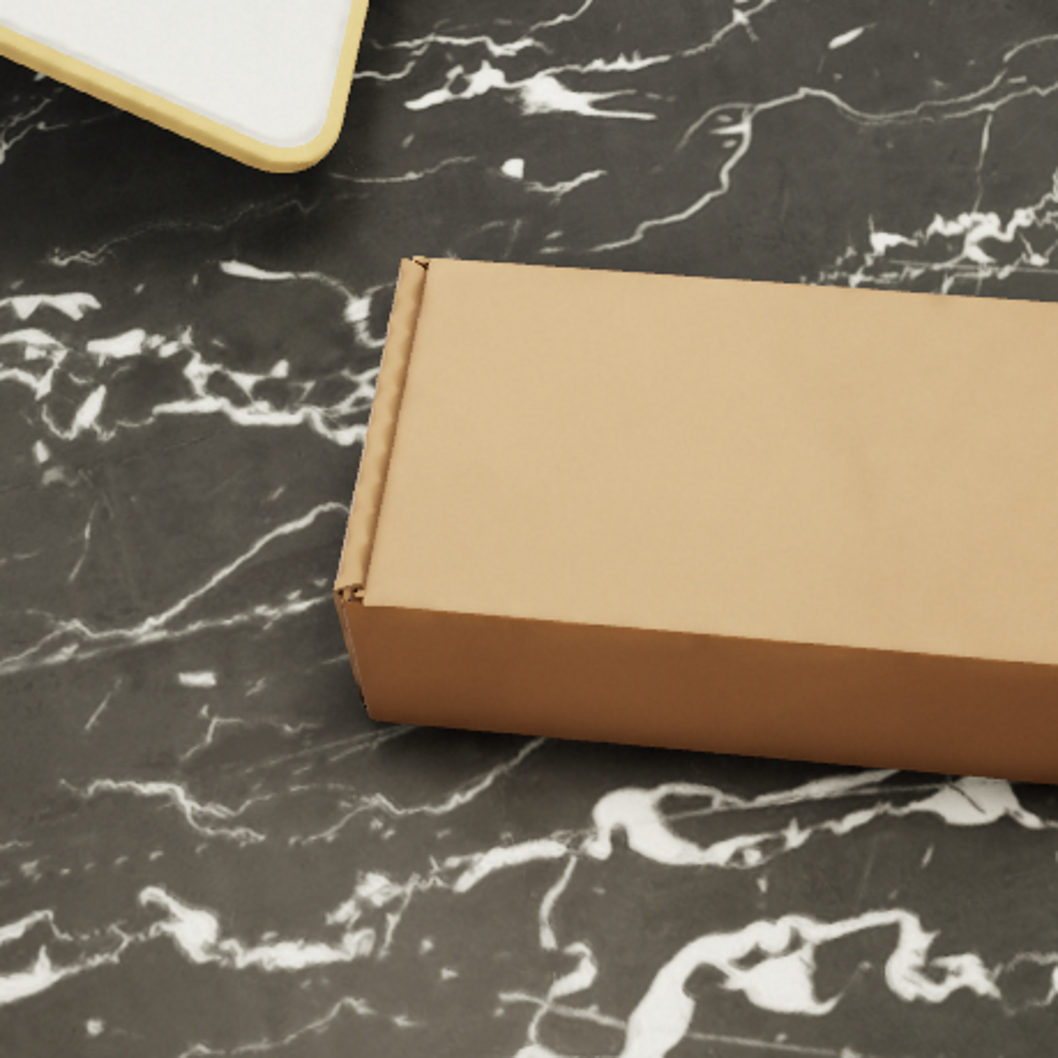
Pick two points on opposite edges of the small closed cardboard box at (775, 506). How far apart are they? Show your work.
Real size ≈ 10.7 cm
Endpoints: (758, 755), (792, 283)
Size in the image = √((792 - 758)² + (755 - 283)²) = 473 px
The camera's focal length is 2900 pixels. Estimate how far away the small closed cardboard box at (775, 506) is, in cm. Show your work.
Distance from the camera = focal length × real size / size in the image = 2900 × 10.7 / 473 = 65.6 cm
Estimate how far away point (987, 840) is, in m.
0.642
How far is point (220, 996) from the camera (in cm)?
63.5
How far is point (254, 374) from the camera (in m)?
0.723
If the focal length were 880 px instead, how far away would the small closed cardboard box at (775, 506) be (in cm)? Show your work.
Distance from the camera = focal length × real size / size in the image = 880 × 10.7 / 473 = 19.9 cm
